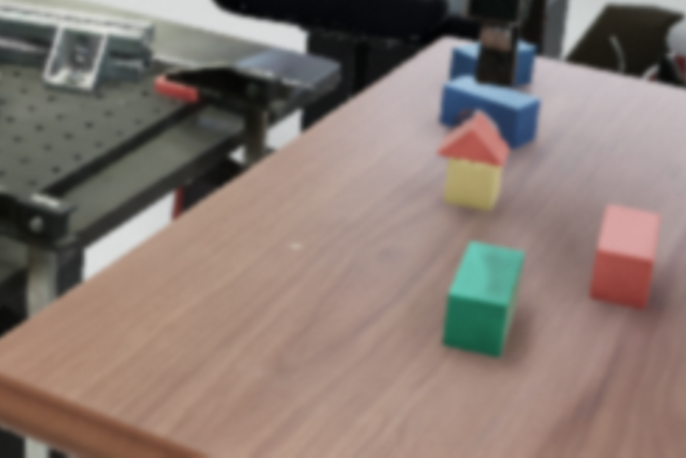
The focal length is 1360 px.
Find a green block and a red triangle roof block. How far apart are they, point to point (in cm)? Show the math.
Green block: pixel (479, 299), depth ≈ 64.6 cm
Red triangle roof block: pixel (476, 147), depth ≈ 79.6 cm
Difference in the image plane ≈ 6.5 cm
Depth difference = 79.6 - 64.6 = 15.0 cm
Total distance = √(difference in the image plane² + depth difference²) = √(6.5² + 15.0²) = 16.3 cm
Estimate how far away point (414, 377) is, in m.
0.633
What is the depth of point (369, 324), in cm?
67.5
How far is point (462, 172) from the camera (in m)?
0.804
